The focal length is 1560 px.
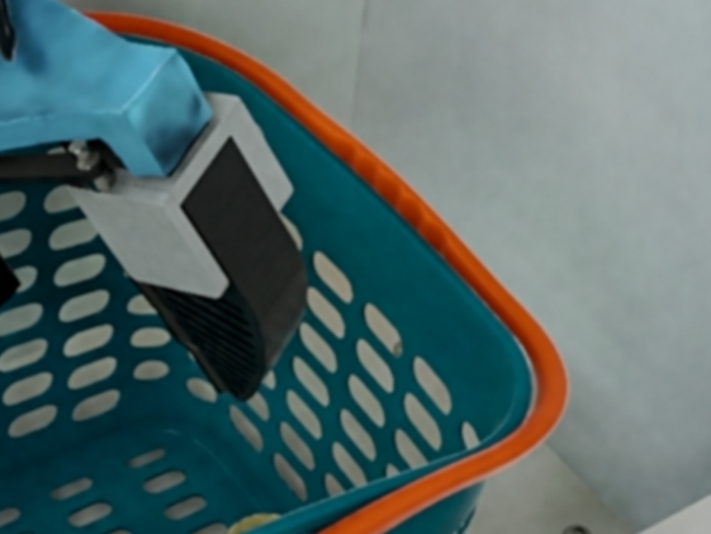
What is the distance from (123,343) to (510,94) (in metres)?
0.200

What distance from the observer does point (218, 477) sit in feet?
2.293

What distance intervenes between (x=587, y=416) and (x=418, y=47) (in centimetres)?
18.5

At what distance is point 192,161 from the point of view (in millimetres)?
352

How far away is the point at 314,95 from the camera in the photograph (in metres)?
0.760

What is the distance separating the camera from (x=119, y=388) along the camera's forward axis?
695 mm

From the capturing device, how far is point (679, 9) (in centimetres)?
57.0

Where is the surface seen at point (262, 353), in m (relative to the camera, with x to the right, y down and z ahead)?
(-0.023, 0.022, 0.393)

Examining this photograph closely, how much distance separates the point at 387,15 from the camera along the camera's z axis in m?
0.730

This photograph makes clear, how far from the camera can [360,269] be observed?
583 mm

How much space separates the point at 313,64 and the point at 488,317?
262mm

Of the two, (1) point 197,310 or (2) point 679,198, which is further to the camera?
(2) point 679,198

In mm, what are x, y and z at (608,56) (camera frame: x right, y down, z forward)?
(99, -82, 610)

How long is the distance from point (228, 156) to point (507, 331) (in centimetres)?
17.8

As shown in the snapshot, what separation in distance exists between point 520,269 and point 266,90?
163mm

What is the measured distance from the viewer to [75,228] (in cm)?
72.0

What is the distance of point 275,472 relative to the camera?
2.214 feet

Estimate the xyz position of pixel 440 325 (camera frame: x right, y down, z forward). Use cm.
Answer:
(3.0, 2.0, 54.5)

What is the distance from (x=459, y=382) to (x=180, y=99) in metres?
0.222
